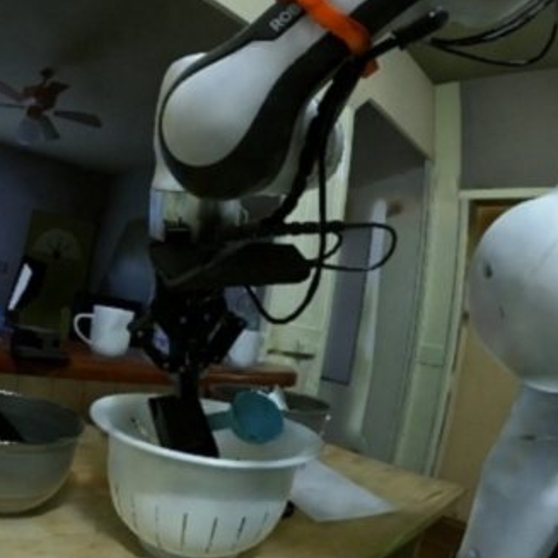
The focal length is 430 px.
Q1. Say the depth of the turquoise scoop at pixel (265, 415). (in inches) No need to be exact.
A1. 20 inches

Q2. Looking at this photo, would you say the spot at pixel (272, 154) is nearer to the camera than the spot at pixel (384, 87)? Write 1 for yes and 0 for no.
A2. 1

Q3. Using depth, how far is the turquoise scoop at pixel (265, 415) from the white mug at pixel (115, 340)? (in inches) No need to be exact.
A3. 16 inches

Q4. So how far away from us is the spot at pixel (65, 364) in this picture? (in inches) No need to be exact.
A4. 27 inches

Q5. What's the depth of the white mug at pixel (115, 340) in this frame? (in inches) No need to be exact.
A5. 31 inches

